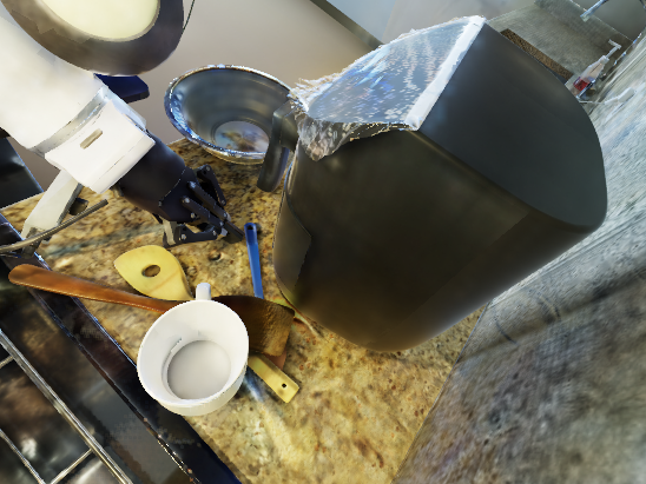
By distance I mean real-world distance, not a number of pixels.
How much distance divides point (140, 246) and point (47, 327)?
0.13 m

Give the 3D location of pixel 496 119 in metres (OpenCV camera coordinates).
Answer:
(0.146, -0.102, 0.249)

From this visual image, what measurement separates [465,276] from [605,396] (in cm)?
12.4

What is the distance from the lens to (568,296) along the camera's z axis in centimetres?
34.0

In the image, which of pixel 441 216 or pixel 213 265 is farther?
pixel 213 265

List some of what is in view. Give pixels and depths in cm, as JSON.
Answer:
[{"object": "blue utensil", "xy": [255, 270], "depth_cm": 51.0}, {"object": "wooden spatula", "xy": [53, 279], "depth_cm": 43.4}, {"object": "film", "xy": [375, 104], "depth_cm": 24.1}, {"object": "wire rack", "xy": [31, 371], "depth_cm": 37.4}, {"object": "white cup", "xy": [191, 356], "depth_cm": 40.0}]

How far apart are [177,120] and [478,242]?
0.50m

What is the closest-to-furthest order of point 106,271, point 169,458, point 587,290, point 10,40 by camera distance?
point 10,40 < point 587,290 < point 169,458 < point 106,271

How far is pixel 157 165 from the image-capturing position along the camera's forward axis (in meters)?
0.37

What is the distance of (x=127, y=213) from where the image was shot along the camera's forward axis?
524 mm

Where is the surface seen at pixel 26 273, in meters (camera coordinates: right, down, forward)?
(-0.330, 0.034, 0.428)

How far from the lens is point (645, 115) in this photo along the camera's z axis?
53.5 cm

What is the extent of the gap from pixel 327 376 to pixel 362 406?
0.06m

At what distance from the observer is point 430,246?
10.18 inches

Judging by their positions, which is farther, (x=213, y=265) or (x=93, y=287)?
(x=213, y=265)

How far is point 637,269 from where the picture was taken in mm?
265

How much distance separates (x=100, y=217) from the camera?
0.51m

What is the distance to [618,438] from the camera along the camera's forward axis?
0.581ft
